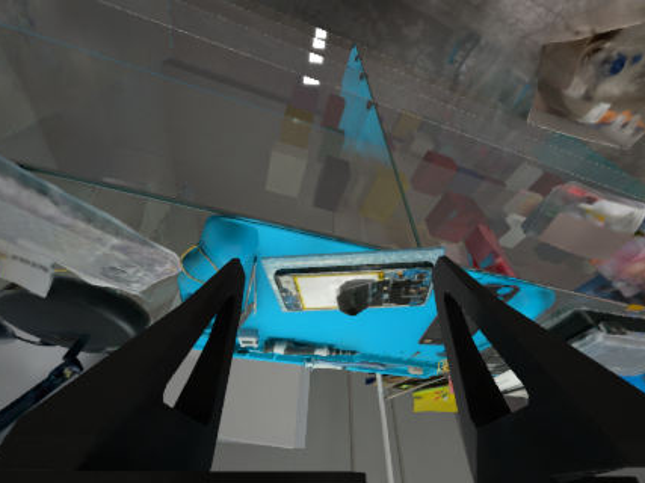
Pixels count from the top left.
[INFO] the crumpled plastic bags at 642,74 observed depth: 106 centimetres
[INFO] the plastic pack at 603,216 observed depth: 49 centimetres
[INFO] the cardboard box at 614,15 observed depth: 94 centimetres
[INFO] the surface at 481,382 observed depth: 10 centimetres
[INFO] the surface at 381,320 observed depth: 37 centimetres
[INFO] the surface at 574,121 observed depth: 135 centimetres
